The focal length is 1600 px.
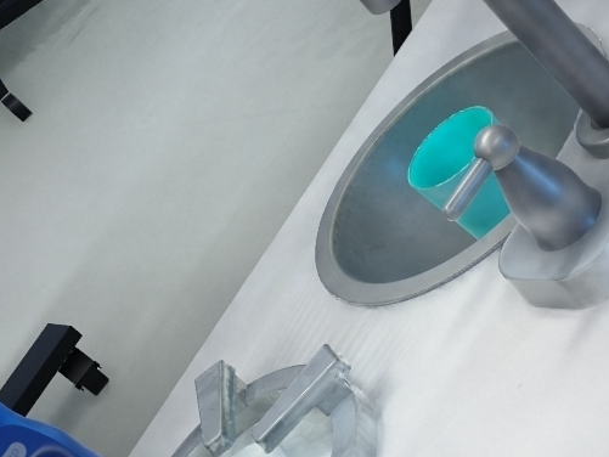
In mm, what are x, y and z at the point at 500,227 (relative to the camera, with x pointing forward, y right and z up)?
(653, 80, 0)

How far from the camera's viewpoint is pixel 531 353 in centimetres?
58.9

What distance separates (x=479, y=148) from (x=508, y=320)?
2.97 inches

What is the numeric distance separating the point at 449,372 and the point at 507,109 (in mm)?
201

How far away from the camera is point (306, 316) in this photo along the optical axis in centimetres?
72.5

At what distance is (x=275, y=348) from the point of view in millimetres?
726

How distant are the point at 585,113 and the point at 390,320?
0.120 meters

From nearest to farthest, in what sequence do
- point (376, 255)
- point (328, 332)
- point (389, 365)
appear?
point (389, 365) < point (328, 332) < point (376, 255)

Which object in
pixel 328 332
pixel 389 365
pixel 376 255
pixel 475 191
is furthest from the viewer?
pixel 376 255

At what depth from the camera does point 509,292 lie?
62.4 cm

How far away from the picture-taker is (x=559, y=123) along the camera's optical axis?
76.0cm

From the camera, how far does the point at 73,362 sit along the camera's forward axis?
191.5 centimetres

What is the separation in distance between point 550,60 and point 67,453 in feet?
0.895

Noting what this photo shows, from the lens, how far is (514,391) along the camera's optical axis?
58.0 centimetres

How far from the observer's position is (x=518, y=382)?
1.912 feet

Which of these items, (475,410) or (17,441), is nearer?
(475,410)

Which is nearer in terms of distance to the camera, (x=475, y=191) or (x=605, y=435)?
(x=605, y=435)

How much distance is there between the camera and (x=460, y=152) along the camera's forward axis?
74.5 cm

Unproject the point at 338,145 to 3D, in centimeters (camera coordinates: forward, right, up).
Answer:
(81.9, 1.7, 4.3)

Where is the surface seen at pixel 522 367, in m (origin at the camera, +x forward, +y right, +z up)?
(0.587, 0.079, -0.051)

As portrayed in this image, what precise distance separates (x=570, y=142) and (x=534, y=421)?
0.413 ft

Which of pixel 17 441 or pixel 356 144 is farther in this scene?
pixel 356 144

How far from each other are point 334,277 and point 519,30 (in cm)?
17.9
